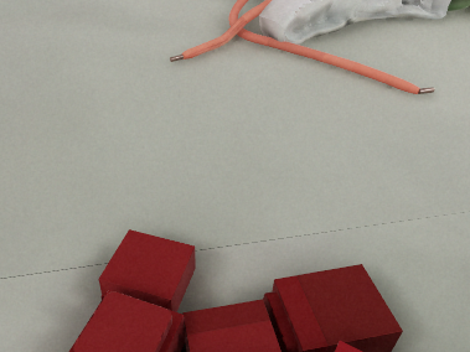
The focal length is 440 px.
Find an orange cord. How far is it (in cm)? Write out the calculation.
Position in the image: (299, 48)
Edge pixels: (239, 31), (431, 92)
Size in pixels = sqrt((431 - 239)^2 + (92 - 31)^2) = 201 px
Real size: about 16.7 cm
Depth = focal length * real size / size in pixels = 440 * 16.7 / 201 = 36.6 cm
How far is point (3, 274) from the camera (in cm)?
19.9
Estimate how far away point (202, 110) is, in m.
0.30
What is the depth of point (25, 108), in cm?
30.7
